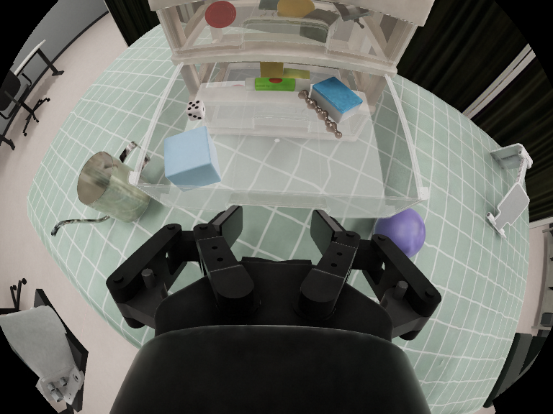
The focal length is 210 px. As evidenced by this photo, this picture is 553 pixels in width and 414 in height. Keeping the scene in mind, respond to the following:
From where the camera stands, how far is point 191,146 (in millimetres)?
137

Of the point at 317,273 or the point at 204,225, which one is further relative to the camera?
the point at 204,225

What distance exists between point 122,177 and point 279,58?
0.644ft

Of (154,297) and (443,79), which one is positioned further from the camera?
(443,79)

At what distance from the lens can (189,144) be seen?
0.452ft

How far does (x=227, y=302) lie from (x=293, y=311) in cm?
2.1

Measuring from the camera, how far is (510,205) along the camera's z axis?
19.9 cm

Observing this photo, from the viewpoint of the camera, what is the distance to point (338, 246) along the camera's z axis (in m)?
0.09

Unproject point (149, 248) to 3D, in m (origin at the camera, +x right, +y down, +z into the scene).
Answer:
(-0.061, 0.020, 0.085)

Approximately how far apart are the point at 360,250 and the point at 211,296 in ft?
0.26

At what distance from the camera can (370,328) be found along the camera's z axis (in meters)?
0.05

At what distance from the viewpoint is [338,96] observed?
171 mm

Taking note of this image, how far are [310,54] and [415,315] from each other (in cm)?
19.1

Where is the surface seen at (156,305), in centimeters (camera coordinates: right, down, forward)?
(-4.5, 3.7, 6.3)

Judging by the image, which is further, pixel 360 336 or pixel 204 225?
pixel 204 225

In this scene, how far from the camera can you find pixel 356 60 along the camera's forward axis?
0.463 ft
